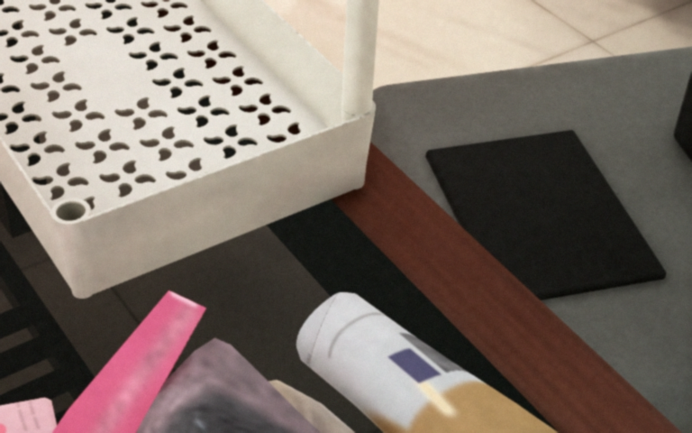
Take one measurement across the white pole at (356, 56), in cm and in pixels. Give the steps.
Real size ≈ 1.6 cm
Edges: (344, 56), (374, 57)
Size in the image = √((374 − 344)² + (57 − 56)²) = 30 px
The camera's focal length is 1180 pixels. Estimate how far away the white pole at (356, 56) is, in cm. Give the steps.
Distance = focal length × real size / size in the image = 1180 × 1.6 / 30 = 62.9 cm
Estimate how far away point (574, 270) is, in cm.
97.9
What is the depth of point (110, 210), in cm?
57.6
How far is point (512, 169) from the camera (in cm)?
107.2
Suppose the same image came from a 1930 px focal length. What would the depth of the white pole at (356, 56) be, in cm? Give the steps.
Distance = focal length × real size / size in the image = 1930 × 1.6 / 30 = 102.9 cm
